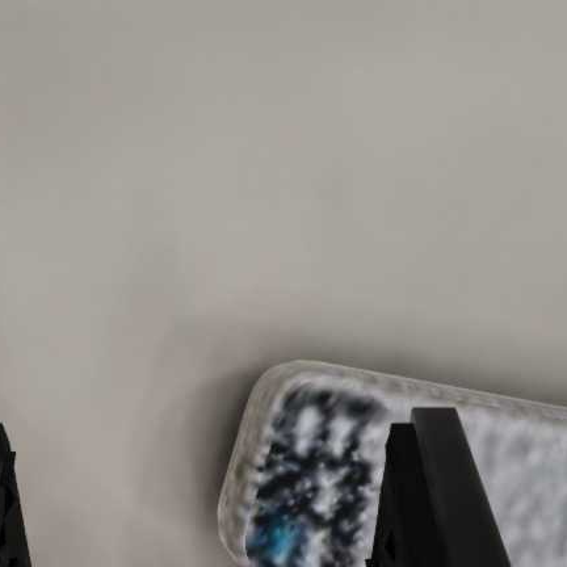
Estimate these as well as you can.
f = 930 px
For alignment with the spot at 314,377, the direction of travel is right.
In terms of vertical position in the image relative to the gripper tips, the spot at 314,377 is further up.
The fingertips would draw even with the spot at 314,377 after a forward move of 3.6 inches.
